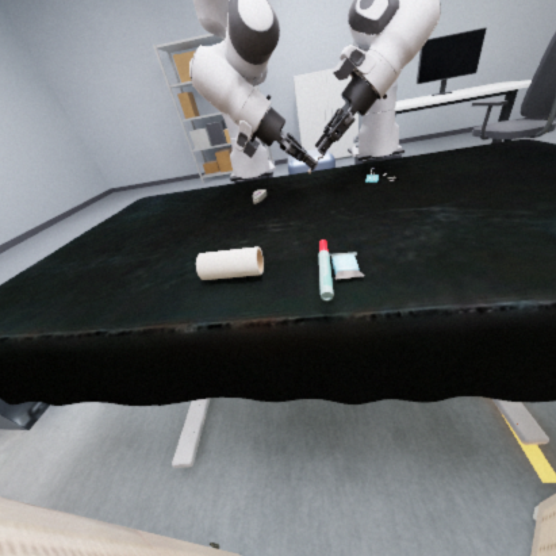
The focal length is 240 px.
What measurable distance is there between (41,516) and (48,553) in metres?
0.04

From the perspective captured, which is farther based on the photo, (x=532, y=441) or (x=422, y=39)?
(x=532, y=441)

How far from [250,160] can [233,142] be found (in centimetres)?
8.7

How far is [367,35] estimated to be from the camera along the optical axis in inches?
18.57

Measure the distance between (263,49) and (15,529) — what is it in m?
0.70

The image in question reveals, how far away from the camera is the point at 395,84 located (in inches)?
28.91

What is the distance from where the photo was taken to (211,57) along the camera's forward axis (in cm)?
48.1

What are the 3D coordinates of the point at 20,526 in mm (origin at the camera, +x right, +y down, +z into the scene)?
(-200, 193, 214)

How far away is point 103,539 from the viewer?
0.28 m

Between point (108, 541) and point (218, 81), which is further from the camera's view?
point (218, 81)

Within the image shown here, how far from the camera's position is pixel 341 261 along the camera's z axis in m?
0.36

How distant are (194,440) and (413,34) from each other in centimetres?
128.9

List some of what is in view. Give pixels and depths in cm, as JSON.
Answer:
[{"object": "wrapped eraser", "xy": [340, 263], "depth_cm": 36.3}, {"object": "white roll", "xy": [221, 260], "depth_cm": 38.3}]

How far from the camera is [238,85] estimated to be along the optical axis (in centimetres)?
50.3

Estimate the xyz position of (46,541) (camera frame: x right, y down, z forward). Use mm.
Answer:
(-186, 213, 221)

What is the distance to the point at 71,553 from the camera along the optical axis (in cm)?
23.0

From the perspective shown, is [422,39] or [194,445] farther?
[194,445]

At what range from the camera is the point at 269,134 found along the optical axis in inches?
21.80
